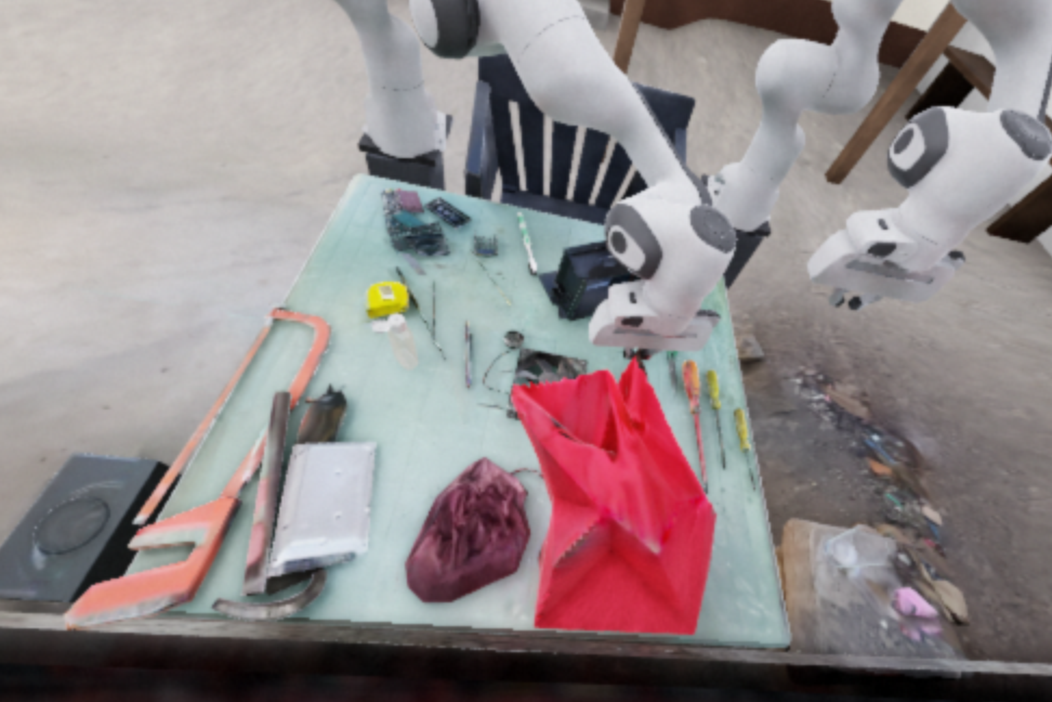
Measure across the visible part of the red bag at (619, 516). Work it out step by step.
Actual span ~ 27.9 cm
Endpoints: (604, 370), (632, 632)
Span in pixels = sqrt((632 - 604)**2 + (632 - 370)**2) = 263 px
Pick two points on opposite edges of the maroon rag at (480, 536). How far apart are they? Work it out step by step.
Actual span ~ 14.0 cm
Endpoints: (428, 514), (522, 554)
Span in pixels = sqrt((522 - 428)**2 + (554 - 514)**2) = 102 px
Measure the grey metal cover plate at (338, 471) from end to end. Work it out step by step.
Actual span ~ 15.8 cm
Endpoints: (317, 567), (326, 444)
Span in pixels = sqrt((326 - 317)**2 + (567 - 444)**2) = 123 px
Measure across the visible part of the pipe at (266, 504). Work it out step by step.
Actual span ~ 26.2 cm
Endpoints: (252, 595), (284, 392)
Span in pixels = sqrt((284 - 252)**2 + (595 - 392)**2) = 206 px
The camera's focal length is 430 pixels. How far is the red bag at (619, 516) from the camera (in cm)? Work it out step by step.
Distance = focal length * actual span / span in pixels = 430 * 27.9 / 263 = 45.6 cm
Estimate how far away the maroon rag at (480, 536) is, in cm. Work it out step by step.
Distance = focal length * actual span / span in pixels = 430 * 14.0 / 102 = 59.0 cm
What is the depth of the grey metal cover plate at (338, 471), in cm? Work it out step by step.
Distance = focal length * actual span / span in pixels = 430 * 15.8 / 123 = 55.2 cm
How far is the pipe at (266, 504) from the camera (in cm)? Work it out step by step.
Distance = focal length * actual span / span in pixels = 430 * 26.2 / 206 = 54.7 cm
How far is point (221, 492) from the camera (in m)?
0.56
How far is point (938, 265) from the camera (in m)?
0.62
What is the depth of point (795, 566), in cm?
121.7
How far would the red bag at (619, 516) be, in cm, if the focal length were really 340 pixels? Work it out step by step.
Distance = focal length * actual span / span in pixels = 340 * 27.9 / 263 = 36.1 cm
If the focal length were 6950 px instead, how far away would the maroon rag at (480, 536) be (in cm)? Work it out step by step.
Distance = focal length * actual span / span in pixels = 6950 * 14.0 / 102 = 953.9 cm
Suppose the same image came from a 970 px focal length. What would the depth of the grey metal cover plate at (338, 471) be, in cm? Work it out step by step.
Distance = focal length * actual span / span in pixels = 970 * 15.8 / 123 = 124.6 cm
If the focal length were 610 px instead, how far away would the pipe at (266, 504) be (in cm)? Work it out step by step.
Distance = focal length * actual span / span in pixels = 610 * 26.2 / 206 = 77.6 cm
